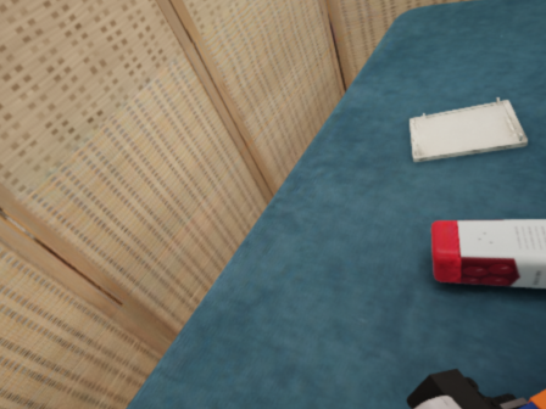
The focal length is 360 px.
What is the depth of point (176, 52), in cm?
76.7
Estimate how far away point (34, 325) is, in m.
0.64
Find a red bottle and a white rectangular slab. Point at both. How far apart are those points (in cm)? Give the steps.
Red bottle: pixel (505, 257), depth ≈ 36.3 cm
White rectangular slab: pixel (501, 123), depth ≈ 53.8 cm
Offset in the image plane ≈ 20.8 cm
Depth offset = 53.8 - 36.3 = 17.5 cm
Total distance = √(offset in the image plane² + depth offset²) = √(20.8² + 17.5²) = 27.2 cm
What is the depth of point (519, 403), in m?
0.30
